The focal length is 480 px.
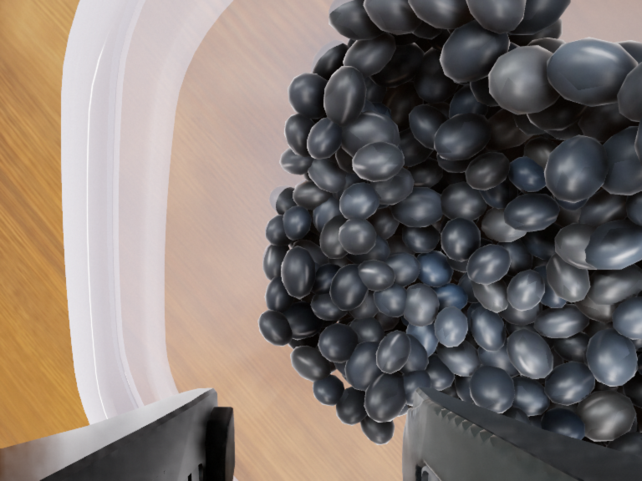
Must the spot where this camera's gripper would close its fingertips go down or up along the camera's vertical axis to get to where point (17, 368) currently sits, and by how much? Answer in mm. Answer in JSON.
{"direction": "down", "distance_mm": 29}

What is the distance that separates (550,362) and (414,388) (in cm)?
2.8

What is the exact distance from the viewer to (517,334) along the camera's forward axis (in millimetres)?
98

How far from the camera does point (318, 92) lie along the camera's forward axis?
0.092 metres

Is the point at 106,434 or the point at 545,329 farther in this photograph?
the point at 545,329

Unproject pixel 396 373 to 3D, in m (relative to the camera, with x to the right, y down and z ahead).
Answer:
(0.016, 0.029, 0.104)

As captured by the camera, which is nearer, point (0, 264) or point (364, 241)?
point (364, 241)

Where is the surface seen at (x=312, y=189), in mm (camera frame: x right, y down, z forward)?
(-2, -11, 103)

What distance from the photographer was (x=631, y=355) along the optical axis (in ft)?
0.287

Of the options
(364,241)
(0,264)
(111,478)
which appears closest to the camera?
(111,478)

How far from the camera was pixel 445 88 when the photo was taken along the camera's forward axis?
0.090m

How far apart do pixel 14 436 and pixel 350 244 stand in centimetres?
25.3

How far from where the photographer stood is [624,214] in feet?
0.281

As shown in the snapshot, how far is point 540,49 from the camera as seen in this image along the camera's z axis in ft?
0.201

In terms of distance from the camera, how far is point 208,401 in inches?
3.03

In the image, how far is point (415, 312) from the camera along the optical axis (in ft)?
0.338

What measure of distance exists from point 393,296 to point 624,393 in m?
0.052

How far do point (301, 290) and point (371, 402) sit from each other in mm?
27

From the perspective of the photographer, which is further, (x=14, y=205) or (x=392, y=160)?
(x=14, y=205)

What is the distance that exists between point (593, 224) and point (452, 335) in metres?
0.034

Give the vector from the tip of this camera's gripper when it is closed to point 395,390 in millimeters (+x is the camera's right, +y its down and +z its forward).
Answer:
(16, -2, 13)

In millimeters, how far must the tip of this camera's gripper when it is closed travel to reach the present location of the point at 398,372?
28

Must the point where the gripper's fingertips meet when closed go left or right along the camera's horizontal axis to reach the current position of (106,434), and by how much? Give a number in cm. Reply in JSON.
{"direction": "left", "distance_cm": 2.2}

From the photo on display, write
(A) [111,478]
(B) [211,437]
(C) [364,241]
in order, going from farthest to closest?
(C) [364,241] > (B) [211,437] > (A) [111,478]

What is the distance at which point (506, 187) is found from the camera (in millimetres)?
93

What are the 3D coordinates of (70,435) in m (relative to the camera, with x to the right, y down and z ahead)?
(-0.025, 0.020, 0.049)

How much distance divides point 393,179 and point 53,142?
0.463ft
